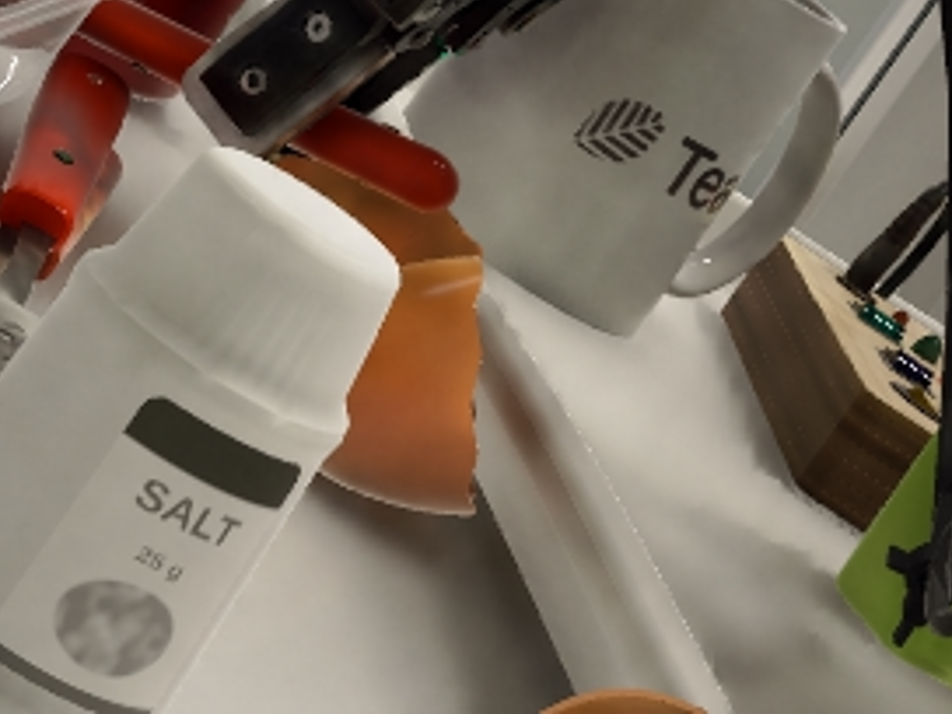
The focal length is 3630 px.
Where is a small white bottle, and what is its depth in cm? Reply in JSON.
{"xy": [78, 540], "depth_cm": 42.4}
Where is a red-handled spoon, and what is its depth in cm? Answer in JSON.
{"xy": [54, 145], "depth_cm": 64.2}
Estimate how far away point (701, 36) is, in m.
0.89
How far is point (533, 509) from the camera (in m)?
0.65
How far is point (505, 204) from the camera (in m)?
0.90
